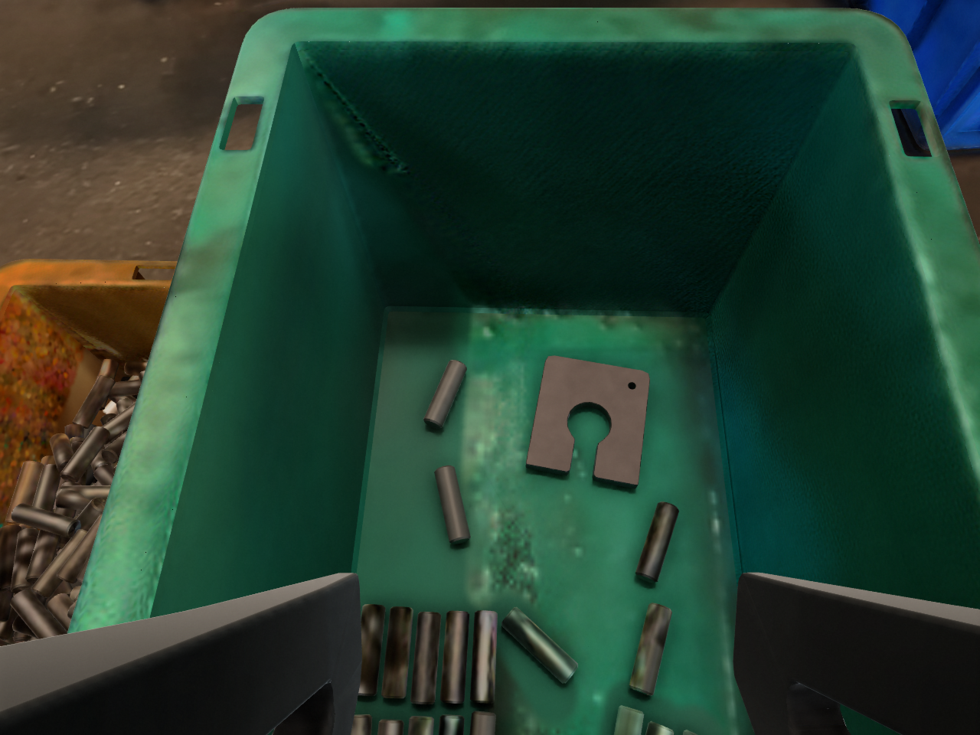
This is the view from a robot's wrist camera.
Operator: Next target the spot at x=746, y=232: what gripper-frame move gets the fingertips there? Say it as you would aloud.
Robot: right: one hundred millimetres; up: sixty millimetres; forward: one hundred ninety-nine millimetres
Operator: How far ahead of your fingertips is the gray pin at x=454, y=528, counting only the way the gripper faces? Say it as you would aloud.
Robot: one hundred eighty-one millimetres
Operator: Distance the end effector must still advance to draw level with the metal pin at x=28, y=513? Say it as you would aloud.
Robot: two hundred thirty-one millimetres
